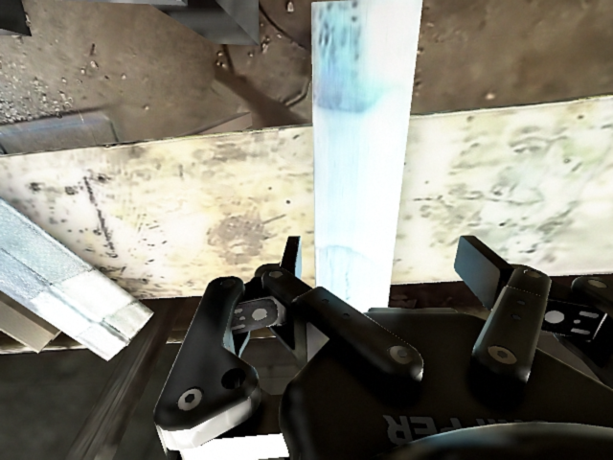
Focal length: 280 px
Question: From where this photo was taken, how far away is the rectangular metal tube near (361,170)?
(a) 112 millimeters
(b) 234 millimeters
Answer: (b)

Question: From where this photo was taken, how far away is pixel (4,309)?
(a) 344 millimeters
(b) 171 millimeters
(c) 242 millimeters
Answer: (a)

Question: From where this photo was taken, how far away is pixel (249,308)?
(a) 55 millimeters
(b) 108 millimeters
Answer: (b)

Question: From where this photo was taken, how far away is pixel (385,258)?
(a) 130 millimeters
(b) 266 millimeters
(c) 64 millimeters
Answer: (b)

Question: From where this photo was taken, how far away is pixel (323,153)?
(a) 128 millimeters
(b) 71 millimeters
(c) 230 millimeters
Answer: (c)

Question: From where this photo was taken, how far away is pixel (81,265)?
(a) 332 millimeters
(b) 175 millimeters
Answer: (a)

